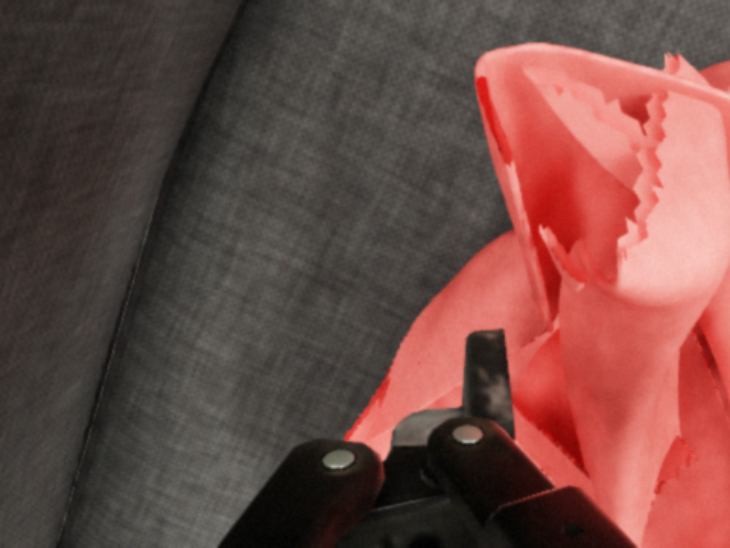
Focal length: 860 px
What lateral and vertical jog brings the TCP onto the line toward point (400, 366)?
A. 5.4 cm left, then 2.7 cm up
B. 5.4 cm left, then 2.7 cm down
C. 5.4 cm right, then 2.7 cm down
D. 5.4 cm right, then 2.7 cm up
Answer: B
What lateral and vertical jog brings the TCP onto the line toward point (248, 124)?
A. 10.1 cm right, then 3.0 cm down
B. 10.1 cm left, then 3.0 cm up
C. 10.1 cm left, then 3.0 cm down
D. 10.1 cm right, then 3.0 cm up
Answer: B
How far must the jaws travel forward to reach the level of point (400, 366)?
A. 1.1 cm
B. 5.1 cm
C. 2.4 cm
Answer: B
